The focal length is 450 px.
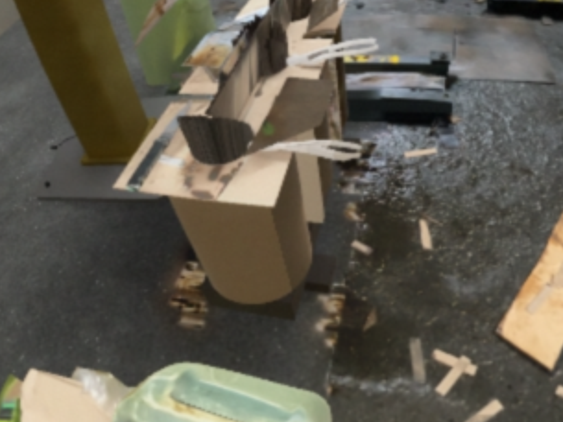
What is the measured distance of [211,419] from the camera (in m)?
0.383

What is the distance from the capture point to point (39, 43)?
930 mm

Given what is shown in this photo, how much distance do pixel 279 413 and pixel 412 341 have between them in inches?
16.41

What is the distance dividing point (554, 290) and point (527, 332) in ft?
0.389

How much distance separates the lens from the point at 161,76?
1.454 metres

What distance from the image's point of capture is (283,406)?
44.8cm

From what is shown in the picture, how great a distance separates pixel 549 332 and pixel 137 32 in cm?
139.8

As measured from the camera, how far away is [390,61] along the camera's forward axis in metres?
1.237

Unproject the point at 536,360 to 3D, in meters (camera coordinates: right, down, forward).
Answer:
(0.444, 0.278, 0.686)

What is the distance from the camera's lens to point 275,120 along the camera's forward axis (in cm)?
61.7

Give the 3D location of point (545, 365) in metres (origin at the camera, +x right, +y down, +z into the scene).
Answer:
(0.458, 0.288, 0.674)

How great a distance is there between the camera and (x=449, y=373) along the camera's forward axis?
716mm

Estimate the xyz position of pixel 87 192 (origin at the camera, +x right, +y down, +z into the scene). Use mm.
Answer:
(-522, -39, 1141)

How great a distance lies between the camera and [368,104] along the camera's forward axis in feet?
3.904

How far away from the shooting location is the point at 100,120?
110.1cm

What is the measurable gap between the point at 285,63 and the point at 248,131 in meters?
0.201

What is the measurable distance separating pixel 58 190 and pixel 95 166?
12.8 cm
